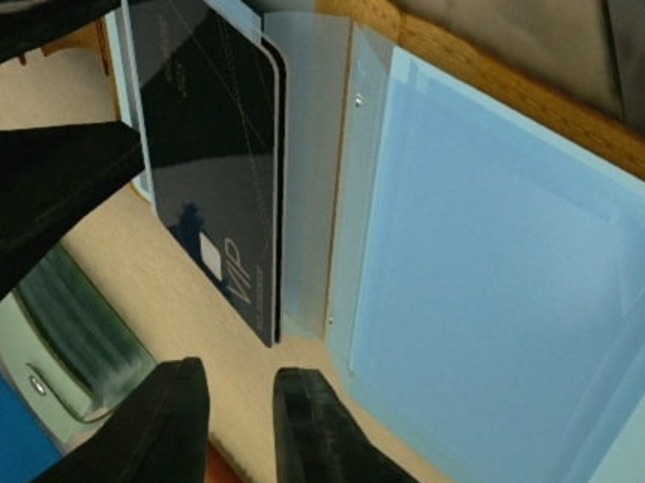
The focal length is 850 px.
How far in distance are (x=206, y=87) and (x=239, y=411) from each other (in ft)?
0.511

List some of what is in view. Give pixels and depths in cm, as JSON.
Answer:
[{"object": "black card", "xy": [212, 210], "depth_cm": 19.4}]

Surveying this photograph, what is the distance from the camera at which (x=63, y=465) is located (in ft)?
0.316

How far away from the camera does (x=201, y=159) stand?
185 mm

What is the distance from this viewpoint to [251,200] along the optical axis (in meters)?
0.173

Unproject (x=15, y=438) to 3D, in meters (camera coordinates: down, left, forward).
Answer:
(0.135, 0.210, 0.573)

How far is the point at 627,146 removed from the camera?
12.0 cm

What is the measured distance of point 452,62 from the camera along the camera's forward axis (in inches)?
5.30

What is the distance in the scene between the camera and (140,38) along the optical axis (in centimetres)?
18.3

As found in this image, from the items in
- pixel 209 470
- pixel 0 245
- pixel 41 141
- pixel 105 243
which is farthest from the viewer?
pixel 209 470

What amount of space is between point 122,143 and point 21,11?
0.186 ft

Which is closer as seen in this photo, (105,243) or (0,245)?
(0,245)

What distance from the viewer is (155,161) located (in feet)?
0.692

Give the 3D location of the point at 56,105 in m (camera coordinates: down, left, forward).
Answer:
(-0.042, 0.082, 0.260)

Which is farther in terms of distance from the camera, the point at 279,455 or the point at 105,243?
the point at 105,243

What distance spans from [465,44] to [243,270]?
8.4 cm

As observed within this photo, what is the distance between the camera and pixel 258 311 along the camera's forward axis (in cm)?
19.8

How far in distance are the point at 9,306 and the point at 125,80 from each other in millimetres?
162
